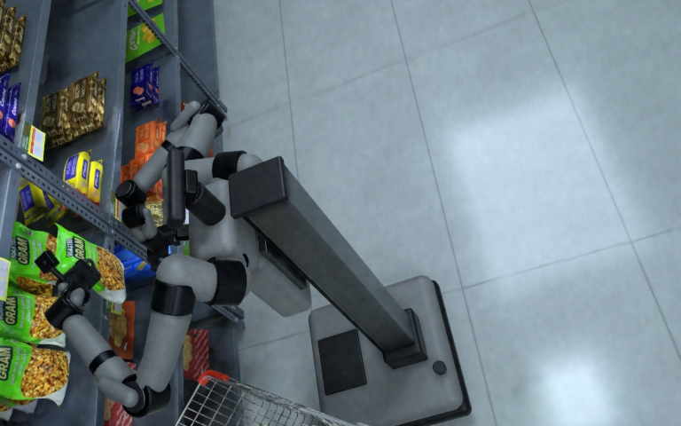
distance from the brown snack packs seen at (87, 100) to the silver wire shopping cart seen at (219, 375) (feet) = 4
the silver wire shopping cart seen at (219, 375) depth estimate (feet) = 6
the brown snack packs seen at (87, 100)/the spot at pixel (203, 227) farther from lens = brown snack packs seen at (87, 100)
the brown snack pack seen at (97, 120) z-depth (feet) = 7
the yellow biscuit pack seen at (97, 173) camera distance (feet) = 7
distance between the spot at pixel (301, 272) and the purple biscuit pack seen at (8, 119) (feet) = 3
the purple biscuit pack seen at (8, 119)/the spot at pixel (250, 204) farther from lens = purple biscuit pack seen at (8, 119)
